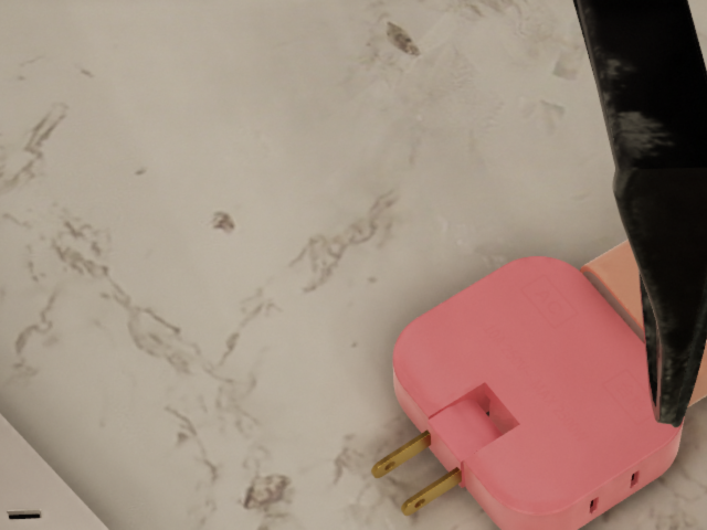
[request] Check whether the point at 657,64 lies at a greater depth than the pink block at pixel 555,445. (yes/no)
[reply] No.
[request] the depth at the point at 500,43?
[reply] 772 mm.
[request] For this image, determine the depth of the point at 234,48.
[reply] 764 mm.
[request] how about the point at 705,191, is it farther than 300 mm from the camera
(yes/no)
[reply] Yes.
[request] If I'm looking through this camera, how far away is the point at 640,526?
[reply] 683 mm.
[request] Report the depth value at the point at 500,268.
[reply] 701 mm.
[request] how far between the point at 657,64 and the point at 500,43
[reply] 249 mm.
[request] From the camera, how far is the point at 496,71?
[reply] 766 mm.
